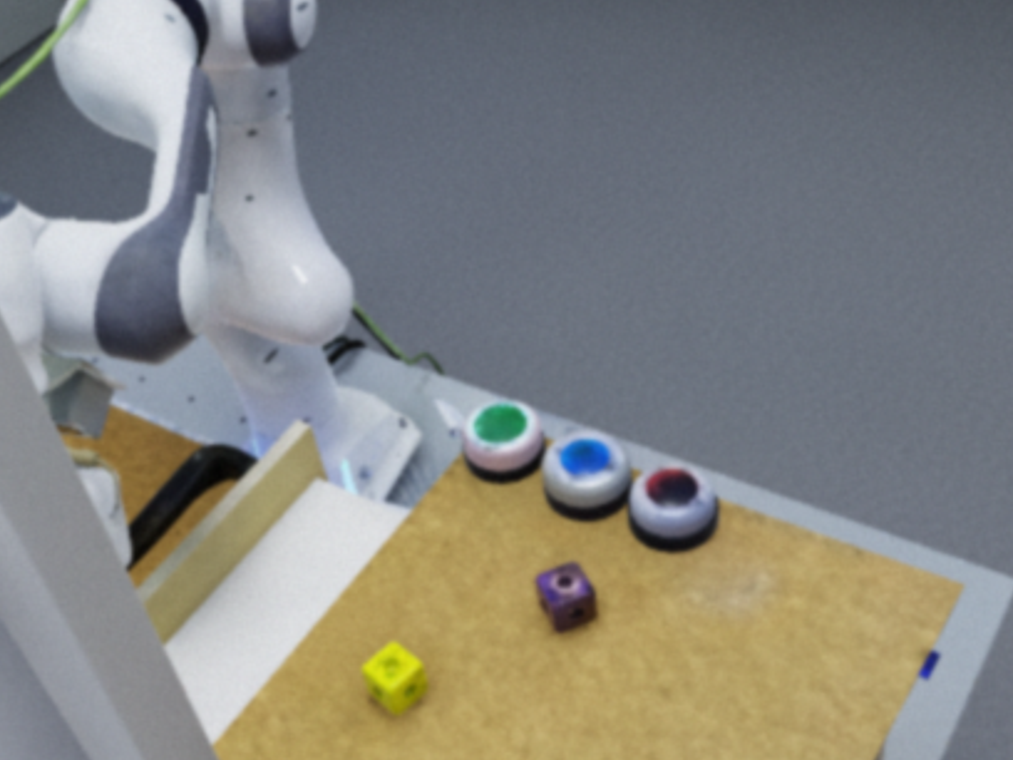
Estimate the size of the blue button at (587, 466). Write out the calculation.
Physical size ≈ 7.5 cm
Opposite edges: (587, 430), (587, 520)
Size in pixels = 520 - 430 = 90 px
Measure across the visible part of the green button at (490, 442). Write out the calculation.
Physical size ≈ 7.0 cm
Opposite edges: (461, 442), (545, 442)
Size in pixels = 545 - 461 = 84 px
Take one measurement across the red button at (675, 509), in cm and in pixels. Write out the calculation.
Physical size ≈ 6.9 cm
Opposite edges: (628, 509), (719, 509)
Size in pixels = 719 - 628 = 91 px
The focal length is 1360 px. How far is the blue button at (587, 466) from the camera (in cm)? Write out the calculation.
Depth = focal length × physical size / size in pixels = 1360 × 7.5 / 90 = 113.3 cm
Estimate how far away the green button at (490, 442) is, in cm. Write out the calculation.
Depth = focal length × physical size / size in pixels = 1360 × 7.0 / 84 = 113.3 cm
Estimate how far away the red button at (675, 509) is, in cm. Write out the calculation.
Depth = focal length × physical size / size in pixels = 1360 × 6.9 / 91 = 103.1 cm
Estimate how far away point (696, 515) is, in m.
1.032
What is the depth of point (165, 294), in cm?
93.8
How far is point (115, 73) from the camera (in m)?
1.044
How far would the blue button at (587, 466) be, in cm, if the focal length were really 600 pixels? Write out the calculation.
Depth = focal length × physical size / size in pixels = 600 × 7.5 / 90 = 50.0 cm
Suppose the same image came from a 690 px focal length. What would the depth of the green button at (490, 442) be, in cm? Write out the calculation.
Depth = focal length × physical size / size in pixels = 690 × 7.0 / 84 = 57.5 cm
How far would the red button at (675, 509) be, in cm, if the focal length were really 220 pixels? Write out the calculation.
Depth = focal length × physical size / size in pixels = 220 × 6.9 / 91 = 16.7 cm
